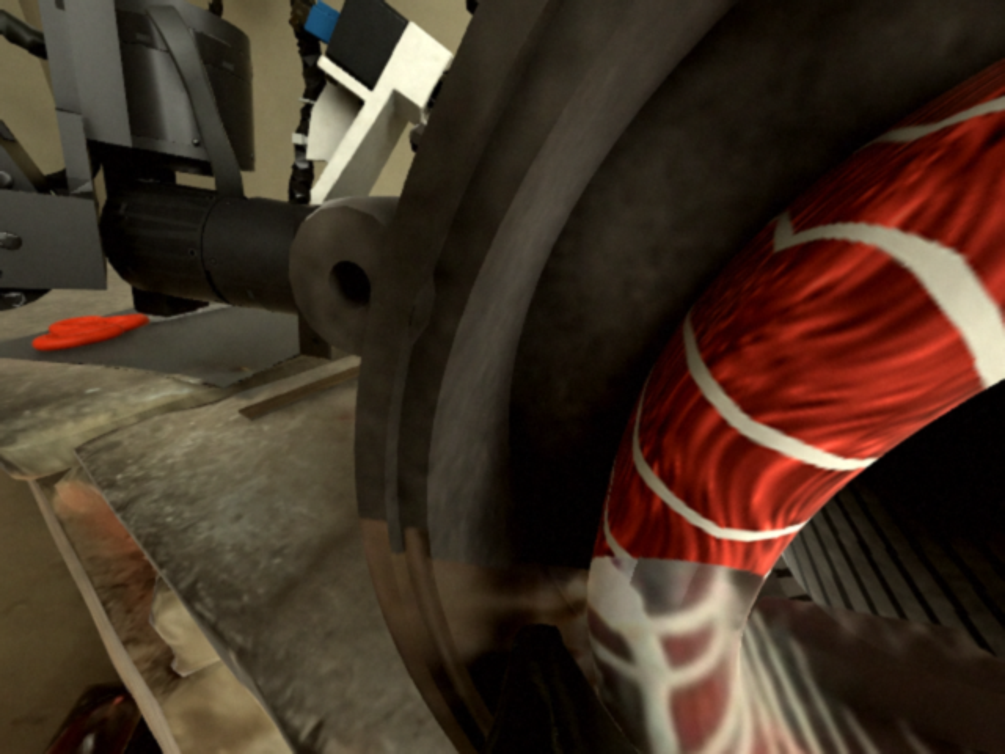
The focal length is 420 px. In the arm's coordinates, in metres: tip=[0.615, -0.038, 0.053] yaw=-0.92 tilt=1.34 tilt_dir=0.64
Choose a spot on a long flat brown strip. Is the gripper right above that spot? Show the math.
Long flat brown strip: pixel (277, 402)
Where the gripper would land: (531, 694)
Gap right in the picture: about -0.201 m
Gap up in the picture: about 0.270 m
Picture right, in the arm's axes = (cos(yaw), sin(yaw)) = (cos(-0.92), sin(-0.92)) = (0.606, -0.796)
Picture up, in the arm's axes = (-sin(yaw), cos(yaw)) = (0.796, 0.606)
Move = gap right * picture right + gap up * picture up = -0.201 * (0.606, -0.796) + 0.270 * (0.796, 0.606) = (0.093, 0.324) m
Goal = tip + move = (0.615, -0.038) + (0.093, 0.324) = (0.708, 0.286) m
Distance to move = sqrt(0.093^2 + 0.324^2) = 0.337 m
Lined up (within 0.02 m)? 0.337 >= 0.02, so no
